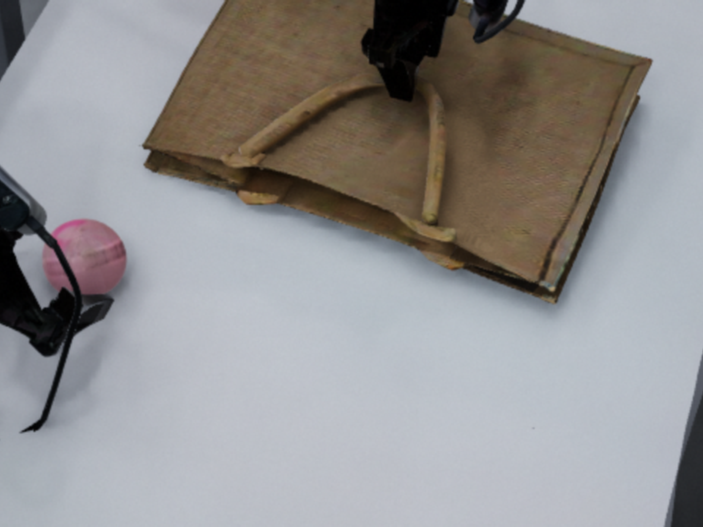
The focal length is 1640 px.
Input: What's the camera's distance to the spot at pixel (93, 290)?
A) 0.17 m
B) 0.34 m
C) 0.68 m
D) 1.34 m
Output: D
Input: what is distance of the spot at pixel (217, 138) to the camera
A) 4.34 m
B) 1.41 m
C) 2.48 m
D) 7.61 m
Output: B
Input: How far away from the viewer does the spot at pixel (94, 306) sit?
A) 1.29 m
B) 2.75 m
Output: A
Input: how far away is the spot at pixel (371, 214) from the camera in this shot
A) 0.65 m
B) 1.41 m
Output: B
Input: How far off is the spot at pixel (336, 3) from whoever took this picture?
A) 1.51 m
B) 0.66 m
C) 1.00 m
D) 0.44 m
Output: A
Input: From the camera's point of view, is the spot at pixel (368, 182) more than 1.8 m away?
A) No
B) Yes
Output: A
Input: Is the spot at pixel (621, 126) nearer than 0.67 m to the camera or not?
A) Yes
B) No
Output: B
